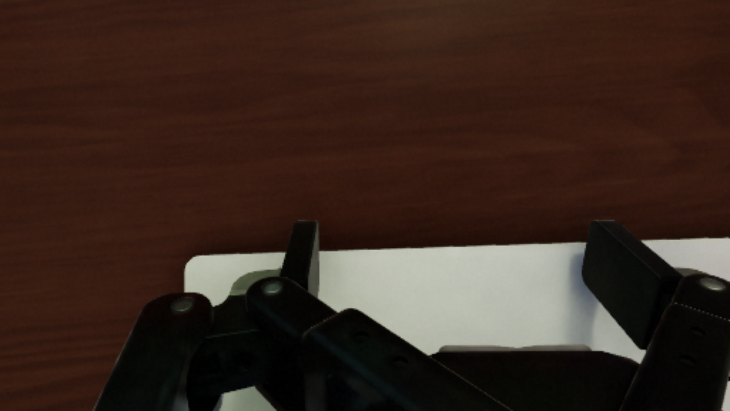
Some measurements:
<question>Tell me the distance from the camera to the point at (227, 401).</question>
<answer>Approx. 0.161 metres.</answer>
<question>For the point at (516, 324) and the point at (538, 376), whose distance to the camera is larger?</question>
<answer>The point at (516, 324).</answer>
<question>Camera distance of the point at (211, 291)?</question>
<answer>Approx. 0.163 metres.</answer>
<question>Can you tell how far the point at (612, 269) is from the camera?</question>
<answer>Approx. 0.142 metres.</answer>
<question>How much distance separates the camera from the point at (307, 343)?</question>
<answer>Approx. 0.090 metres.</answer>
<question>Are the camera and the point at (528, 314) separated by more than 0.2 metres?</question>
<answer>No.</answer>
